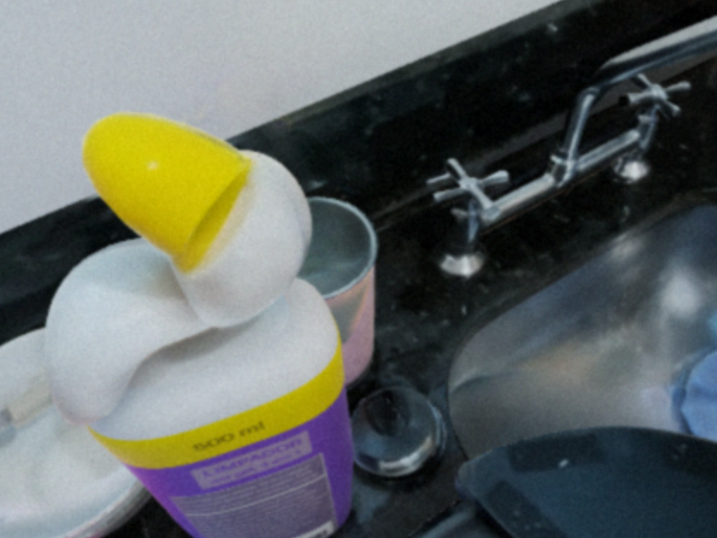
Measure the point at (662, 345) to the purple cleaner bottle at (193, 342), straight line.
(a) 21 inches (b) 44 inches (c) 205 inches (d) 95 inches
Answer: a
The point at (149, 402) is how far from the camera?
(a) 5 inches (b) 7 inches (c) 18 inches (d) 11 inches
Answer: b
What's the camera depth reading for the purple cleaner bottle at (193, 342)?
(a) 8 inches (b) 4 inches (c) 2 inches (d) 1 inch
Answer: a
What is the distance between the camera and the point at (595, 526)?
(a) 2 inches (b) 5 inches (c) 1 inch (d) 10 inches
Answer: d
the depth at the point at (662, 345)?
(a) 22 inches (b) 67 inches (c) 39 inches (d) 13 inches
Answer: a
